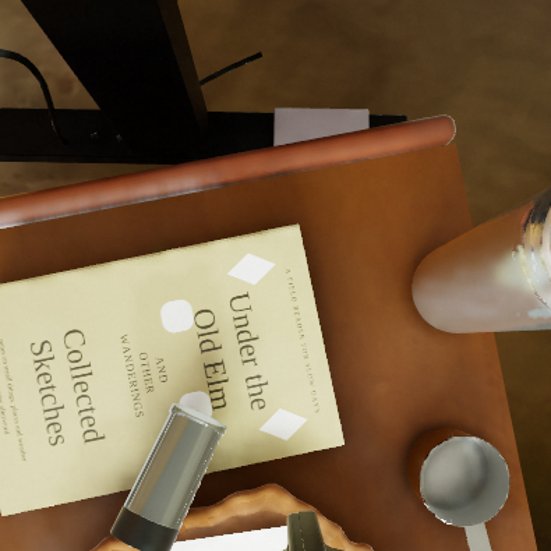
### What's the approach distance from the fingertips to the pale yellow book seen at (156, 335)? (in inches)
4.3 inches or so.

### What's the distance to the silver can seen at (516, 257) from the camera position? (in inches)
Roughly 6.6 inches.

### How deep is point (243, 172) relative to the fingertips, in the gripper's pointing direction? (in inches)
About 5.4 inches along the axis.

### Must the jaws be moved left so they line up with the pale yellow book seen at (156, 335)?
yep

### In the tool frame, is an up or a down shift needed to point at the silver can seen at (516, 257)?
Shift up.

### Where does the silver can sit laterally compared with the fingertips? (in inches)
Looks like 3.2 inches right.

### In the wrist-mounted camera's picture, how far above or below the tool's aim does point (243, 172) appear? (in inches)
Move 7.2 inches up.

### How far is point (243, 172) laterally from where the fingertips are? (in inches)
1.2 inches left, more or less.

